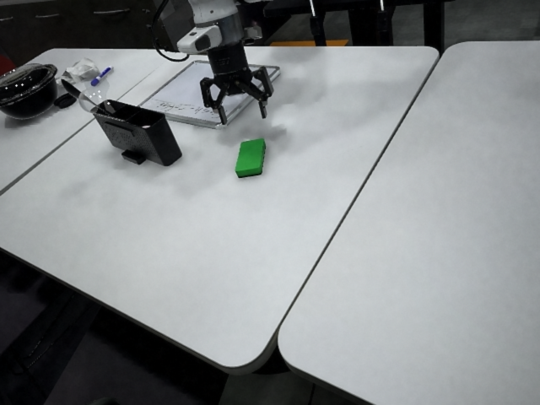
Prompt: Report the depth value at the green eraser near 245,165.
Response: Roughly 0.890 meters.

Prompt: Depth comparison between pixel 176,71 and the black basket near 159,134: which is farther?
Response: Pixel 176,71.

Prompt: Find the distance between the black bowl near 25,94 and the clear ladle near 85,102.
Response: Roughly 0.623 meters.

